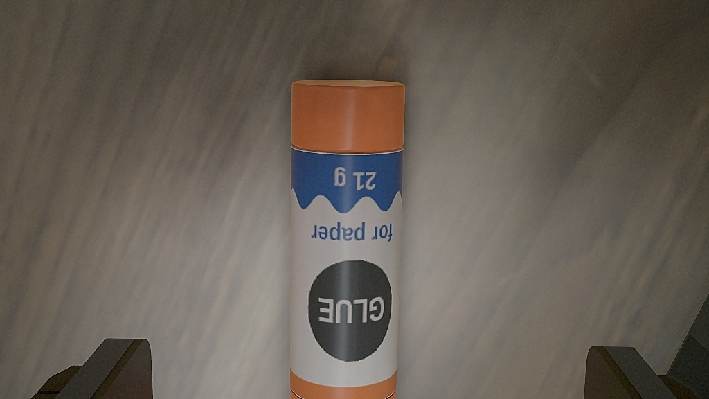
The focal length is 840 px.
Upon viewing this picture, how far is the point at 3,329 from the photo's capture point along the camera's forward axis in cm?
23.5

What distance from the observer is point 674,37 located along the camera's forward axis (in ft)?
0.717

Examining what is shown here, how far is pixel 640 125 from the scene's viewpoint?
223mm

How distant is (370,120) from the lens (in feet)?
0.644

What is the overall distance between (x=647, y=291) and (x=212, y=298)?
0.393 ft

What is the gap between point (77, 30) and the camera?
8.61 inches

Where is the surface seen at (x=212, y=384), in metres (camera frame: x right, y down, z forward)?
(-0.040, 0.052, 0.238)

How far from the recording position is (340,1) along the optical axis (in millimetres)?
217

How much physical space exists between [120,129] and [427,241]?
0.287 feet

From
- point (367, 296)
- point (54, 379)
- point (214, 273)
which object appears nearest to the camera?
point (54, 379)

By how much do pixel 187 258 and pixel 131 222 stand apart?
0.018m

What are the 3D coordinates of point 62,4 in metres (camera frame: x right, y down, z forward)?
(-0.075, -0.050, 0.218)

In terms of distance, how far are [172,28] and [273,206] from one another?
2.12 inches

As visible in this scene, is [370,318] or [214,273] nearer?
[370,318]

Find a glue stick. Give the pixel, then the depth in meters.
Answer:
(357, 362), 0.207 meters

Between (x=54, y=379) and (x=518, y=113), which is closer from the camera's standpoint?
(x=54, y=379)

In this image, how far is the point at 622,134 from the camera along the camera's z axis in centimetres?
22.3

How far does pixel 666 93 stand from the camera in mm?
221
